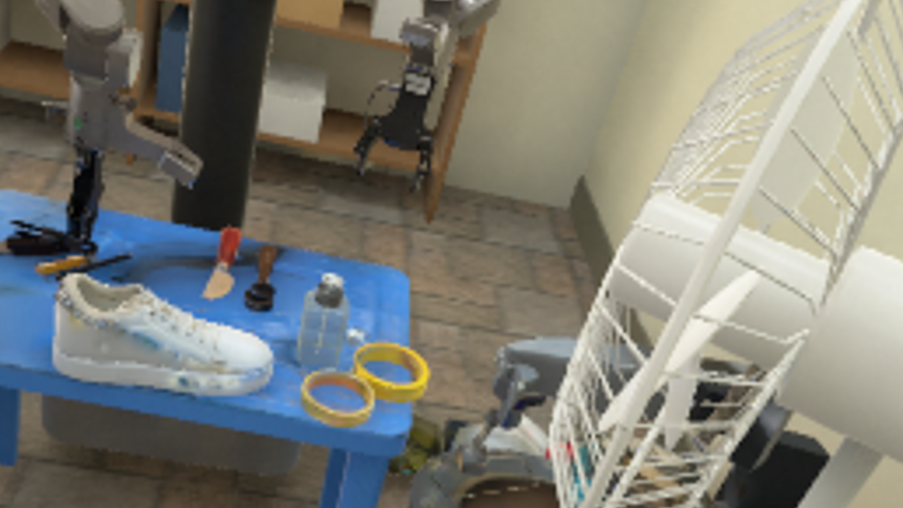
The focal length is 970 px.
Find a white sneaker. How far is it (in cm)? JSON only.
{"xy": [215, 362], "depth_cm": 115.2}
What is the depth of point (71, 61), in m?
1.15
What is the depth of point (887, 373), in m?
0.52
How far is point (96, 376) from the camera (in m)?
1.14
